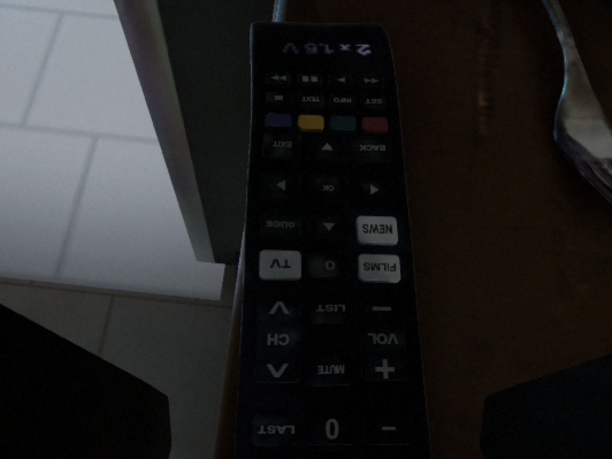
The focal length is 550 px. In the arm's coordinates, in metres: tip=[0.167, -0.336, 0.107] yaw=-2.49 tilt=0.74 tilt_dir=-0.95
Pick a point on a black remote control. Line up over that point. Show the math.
Black remote control: at (305, 251)
Spot straight below the gripper: (319, 424)
Gap right in the picture ≈ -0.002 m
Gap up in the picture ≈ 0.040 m
Picture right, in the arm's axes = (cos(yaw), sin(yaw)) = (cos(-2.49), sin(-2.49)) = (-0.795, -0.606)
Picture up, in the arm's axes = (-sin(yaw), cos(yaw)) = (0.606, -0.795)
Move = gap right × picture right + gap up × picture up = -0.002 × (-0.795, -0.606) + 0.040 × (0.606, -0.795) = (0.026, -0.031) m
Target = tip + move = (0.167, -0.336) + (0.026, -0.031) = (0.193, -0.367) m
Length of the move = √(0.026² + (-0.031)²) = 0.040 m
Lined up before moving (within 0.02 m)? 0.040 ≥ 0.02, so no
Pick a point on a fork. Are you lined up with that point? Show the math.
Fork: at (599, 140)
Spot straight below the gripper: (319, 424)
Gap right in the picture ≈ 0.098 m
Gap up in the picture ≈ 0.090 m
Picture right, in the arm's axes = (cos(yaw), sin(yaw)) = (cos(-2.49), sin(-2.49)) = (-0.795, -0.606)
Picture up, in the arm's axes = (-sin(yaw), cos(yaw)) = (0.606, -0.795)
Move = gap right × picture right + gap up × picture up = 0.098 × (-0.795, -0.606) + 0.090 × (0.606, -0.795) = (-0.023, -0.131) m
Target = tip + move = (0.167, -0.336) + (-0.023, -0.131) = (0.144, -0.467) m
Length of the move = √((-0.023)² + (-0.131)²) = 0.133 m
Lined up (within 0.02 m)? 0.133 ≥ 0.02, so no
